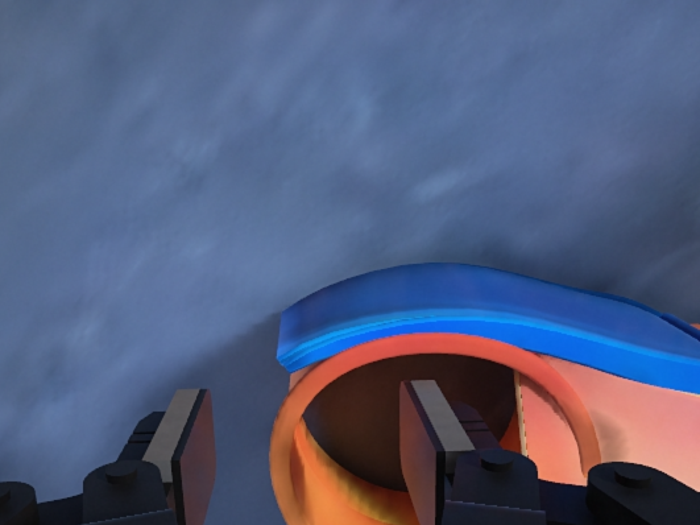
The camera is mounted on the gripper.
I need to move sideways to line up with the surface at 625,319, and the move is 8.3 cm to the right.
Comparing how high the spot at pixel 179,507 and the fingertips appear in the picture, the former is lower.
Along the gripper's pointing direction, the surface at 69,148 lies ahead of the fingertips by 6.8 cm.
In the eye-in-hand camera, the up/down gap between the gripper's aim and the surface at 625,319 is 1.5 cm up.
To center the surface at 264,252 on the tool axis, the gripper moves 1.2 cm to the left and 2.8 cm up.
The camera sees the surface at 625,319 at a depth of 18.2 cm.
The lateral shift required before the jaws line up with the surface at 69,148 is 6.8 cm to the left.
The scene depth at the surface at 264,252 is 20.8 cm.
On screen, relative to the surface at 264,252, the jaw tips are lower.
